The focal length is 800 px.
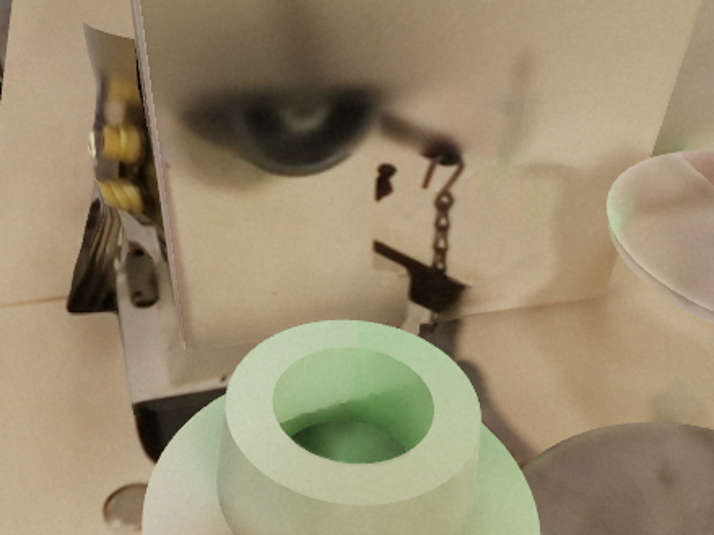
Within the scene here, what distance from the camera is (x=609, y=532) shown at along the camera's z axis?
21.0cm

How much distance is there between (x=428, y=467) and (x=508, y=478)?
1.9 centimetres

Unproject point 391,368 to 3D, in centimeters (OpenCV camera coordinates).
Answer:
(0.3, 1.0, 7.6)

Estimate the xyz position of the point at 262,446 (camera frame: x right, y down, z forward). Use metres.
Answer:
(-0.008, 0.015, 0.065)

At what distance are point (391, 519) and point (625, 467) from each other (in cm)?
18.2

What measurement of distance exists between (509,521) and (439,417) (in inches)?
0.58

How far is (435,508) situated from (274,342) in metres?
0.02

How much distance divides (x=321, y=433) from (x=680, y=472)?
17.6 cm

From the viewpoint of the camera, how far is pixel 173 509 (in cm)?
7.4

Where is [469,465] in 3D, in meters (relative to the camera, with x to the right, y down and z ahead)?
(0.009, 0.017, 0.067)

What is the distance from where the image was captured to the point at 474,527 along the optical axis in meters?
0.07

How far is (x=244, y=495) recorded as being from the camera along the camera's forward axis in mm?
66

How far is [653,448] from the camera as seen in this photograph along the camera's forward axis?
0.23m

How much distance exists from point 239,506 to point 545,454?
174 mm

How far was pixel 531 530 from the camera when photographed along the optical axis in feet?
0.25

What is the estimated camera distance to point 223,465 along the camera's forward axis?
0.07 meters

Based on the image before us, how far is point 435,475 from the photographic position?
64 mm

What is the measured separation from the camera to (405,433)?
0.258 feet
